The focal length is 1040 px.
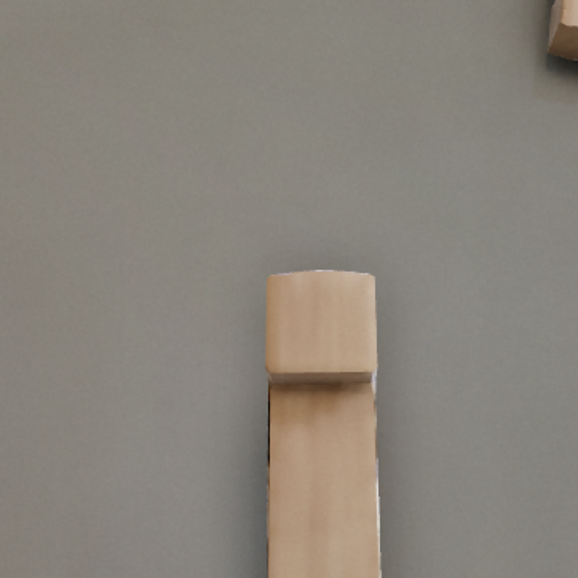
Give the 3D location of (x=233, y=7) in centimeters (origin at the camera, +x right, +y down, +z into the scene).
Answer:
(-0.9, -4.6, 16.9)

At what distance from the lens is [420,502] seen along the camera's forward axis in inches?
5.64

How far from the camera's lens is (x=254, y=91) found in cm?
16.4

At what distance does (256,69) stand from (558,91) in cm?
4.8

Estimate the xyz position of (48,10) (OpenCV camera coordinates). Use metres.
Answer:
(-0.039, -0.046, 0.170)

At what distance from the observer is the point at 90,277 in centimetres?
15.5

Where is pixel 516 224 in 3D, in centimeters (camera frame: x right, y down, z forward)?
(3.5, -1.0, 15.6)

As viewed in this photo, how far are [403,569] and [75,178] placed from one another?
0.075 metres

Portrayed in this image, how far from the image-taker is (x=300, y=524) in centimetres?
10.3

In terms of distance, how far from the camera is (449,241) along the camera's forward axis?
0.510 ft

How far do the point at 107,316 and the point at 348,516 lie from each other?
0.202 feet

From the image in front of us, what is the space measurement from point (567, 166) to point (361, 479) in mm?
75

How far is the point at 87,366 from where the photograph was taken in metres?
0.150

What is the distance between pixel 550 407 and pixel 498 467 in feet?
0.037

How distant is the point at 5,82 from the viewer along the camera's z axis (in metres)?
0.165

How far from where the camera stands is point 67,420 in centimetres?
14.8

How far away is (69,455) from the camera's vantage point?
14.6 centimetres

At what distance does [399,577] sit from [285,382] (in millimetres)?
46
